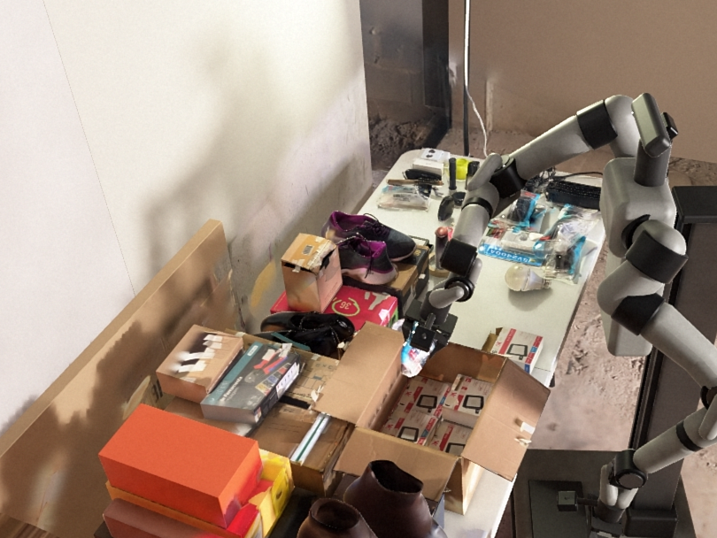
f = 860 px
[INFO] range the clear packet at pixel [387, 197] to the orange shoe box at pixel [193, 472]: 4 feet.
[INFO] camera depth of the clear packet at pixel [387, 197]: 9 feet.
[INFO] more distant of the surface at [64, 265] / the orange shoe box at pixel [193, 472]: The surface at [64, 265].
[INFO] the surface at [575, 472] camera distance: 8 feet.
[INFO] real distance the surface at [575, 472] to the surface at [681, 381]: 2 feet.
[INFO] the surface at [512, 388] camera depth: 6 feet.
